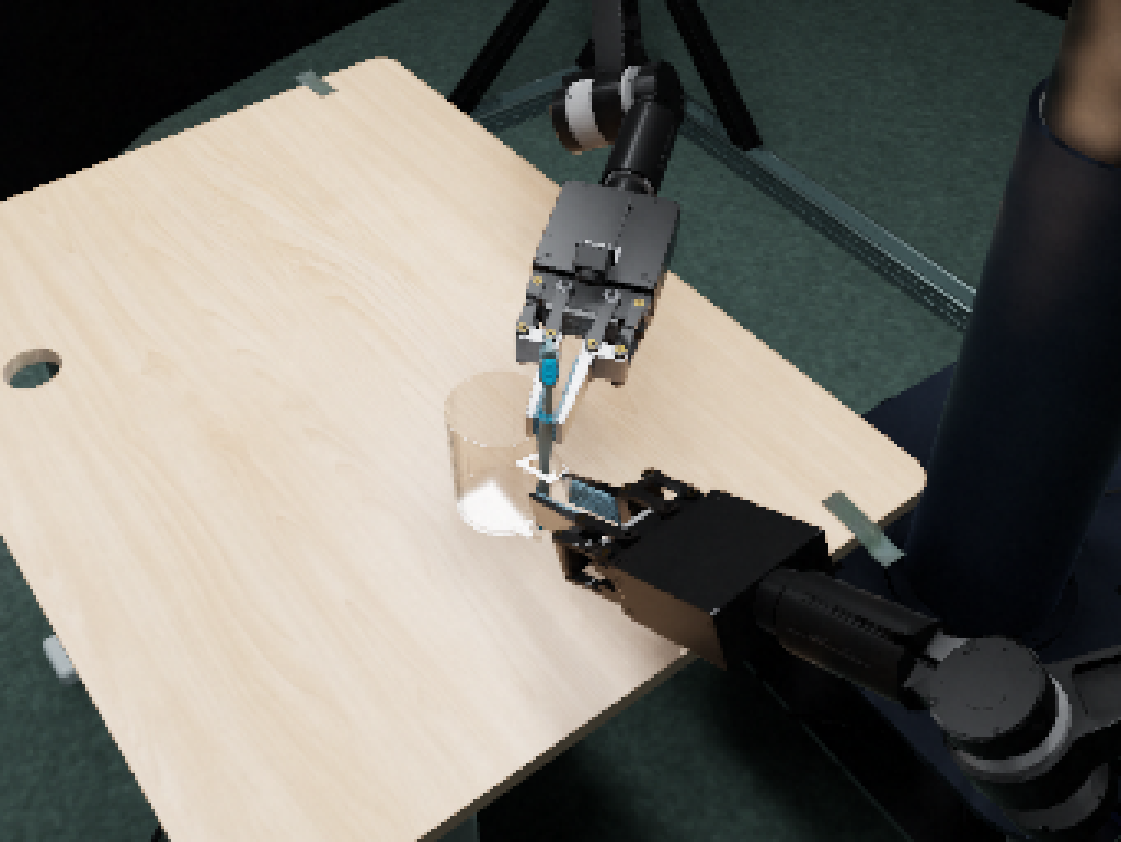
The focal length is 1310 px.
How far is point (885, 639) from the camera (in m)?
0.66
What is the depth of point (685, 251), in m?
2.22
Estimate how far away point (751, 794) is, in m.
1.48
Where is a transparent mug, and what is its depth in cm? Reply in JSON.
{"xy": [481, 435], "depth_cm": 99.7}
